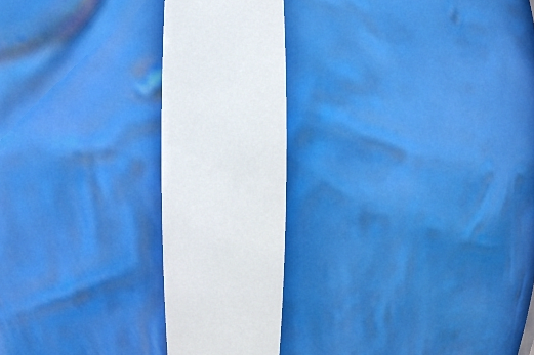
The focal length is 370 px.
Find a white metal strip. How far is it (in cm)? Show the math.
Location: (212, 127)
Opposite edges: (162, 149), (285, 149)
Size in the image = 285 − 162 = 123 px
Physical size ≈ 4.5 cm
Depth = focal length × physical size ÷ size in the image = 370 × 4.5 ÷ 123 = 13.5 cm
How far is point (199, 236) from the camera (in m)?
0.136
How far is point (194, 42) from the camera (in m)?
0.135
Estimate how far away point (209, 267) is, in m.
0.136
